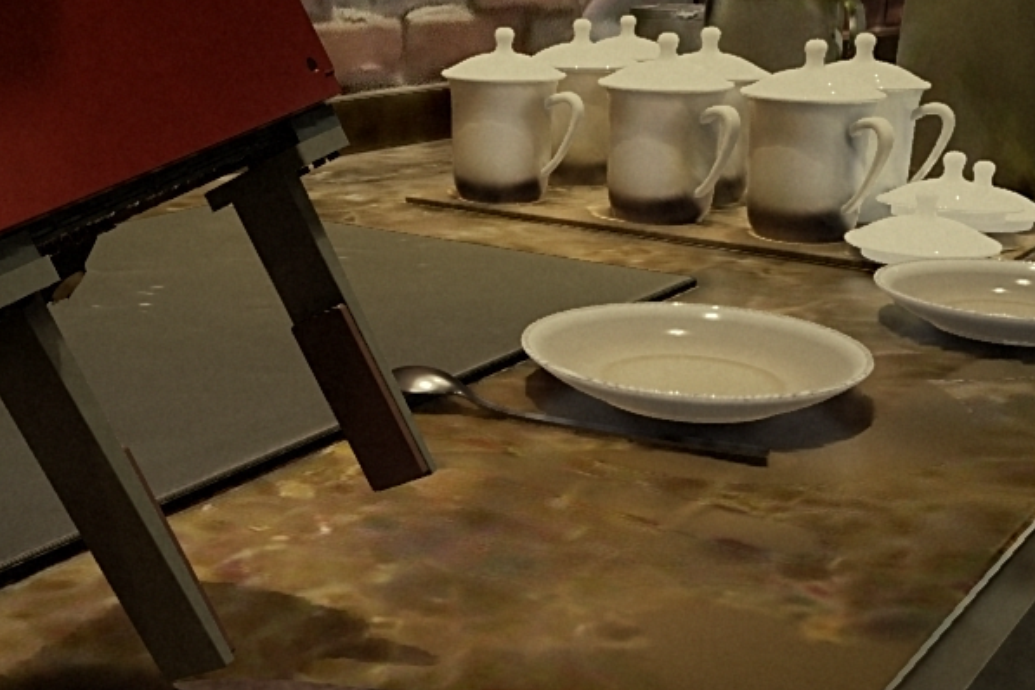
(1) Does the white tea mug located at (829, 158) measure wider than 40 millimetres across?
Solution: Yes
